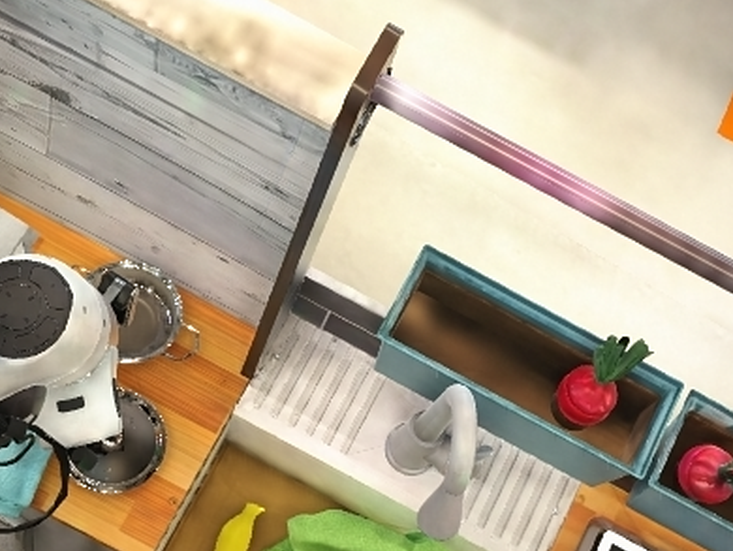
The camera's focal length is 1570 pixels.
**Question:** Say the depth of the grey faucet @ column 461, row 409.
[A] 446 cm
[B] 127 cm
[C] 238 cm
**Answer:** [B]

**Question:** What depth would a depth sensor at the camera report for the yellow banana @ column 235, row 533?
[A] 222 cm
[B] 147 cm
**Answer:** [B]

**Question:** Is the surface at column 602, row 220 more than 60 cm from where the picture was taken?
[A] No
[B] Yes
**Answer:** [B]

